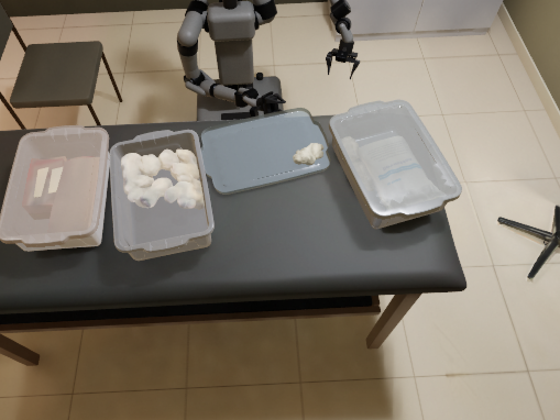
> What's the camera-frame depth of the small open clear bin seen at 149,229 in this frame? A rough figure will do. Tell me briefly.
Close to 4 feet.
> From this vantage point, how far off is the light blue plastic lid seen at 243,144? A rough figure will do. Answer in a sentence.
The light blue plastic lid seen at 243,144 sits about 5 feet away.
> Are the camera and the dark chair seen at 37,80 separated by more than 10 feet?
No
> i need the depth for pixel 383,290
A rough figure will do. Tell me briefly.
It's 4 feet away.
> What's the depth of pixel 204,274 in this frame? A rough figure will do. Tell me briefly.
Around 4 feet.
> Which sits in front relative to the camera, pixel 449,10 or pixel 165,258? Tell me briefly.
Pixel 165,258, it seems.
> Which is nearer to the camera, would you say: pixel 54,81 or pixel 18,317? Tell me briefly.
That would be pixel 18,317.
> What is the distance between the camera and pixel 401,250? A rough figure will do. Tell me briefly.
4 feet or so.
